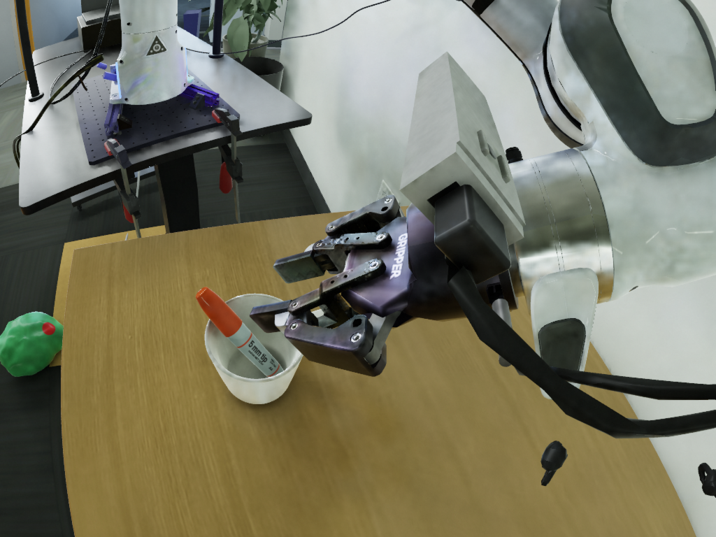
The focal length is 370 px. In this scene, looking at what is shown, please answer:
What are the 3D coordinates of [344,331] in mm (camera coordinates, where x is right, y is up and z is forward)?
(-7, -33, 191)

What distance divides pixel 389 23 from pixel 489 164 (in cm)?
107.3

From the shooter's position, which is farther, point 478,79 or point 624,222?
point 478,79

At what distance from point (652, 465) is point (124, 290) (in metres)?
0.819

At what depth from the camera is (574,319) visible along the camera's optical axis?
0.152 m

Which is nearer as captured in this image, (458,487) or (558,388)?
(558,388)

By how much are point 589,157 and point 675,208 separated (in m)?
0.049

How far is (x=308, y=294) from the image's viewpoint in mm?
229

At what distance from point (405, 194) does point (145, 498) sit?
368 mm

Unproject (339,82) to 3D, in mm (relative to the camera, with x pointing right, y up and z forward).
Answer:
(-72, 720, 1298)

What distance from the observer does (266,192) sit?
174.3 cm

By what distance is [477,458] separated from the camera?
1.216 feet

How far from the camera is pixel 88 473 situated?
0.261 meters

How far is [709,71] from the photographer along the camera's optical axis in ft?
0.294

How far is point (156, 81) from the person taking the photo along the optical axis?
55.1 cm

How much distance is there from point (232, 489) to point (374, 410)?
6.98 inches

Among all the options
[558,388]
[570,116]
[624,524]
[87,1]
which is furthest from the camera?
[87,1]

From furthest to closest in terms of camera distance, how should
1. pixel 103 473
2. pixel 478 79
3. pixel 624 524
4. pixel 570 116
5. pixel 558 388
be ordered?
pixel 478 79 > pixel 624 524 > pixel 103 473 > pixel 570 116 > pixel 558 388

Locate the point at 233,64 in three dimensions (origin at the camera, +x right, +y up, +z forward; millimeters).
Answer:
(-340, 558, 857)

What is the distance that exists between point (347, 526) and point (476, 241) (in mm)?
336

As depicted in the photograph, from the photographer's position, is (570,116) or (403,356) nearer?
(570,116)

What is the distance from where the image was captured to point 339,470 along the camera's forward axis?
13.25 inches

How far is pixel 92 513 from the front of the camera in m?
0.235
